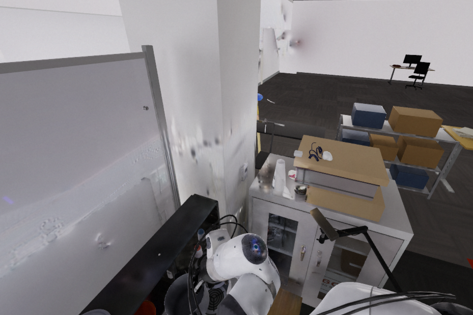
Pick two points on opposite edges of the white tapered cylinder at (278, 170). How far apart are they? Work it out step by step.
Actual span: about 20.9 cm
Endpoints: (278, 159), (278, 191)
Span in pixels = 191 - 159 = 32 px
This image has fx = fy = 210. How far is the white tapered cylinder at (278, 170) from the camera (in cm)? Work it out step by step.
Distance from the camera = focal length * actual span / span in pixels = 210 * 20.9 / 32 = 137.2 cm
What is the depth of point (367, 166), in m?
1.10
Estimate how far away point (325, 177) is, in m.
1.11
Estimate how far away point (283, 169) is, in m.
1.24
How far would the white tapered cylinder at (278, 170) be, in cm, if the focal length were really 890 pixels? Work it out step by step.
Distance from the camera = focal length * actual span / span in pixels = 890 * 20.9 / 32 = 581.3 cm
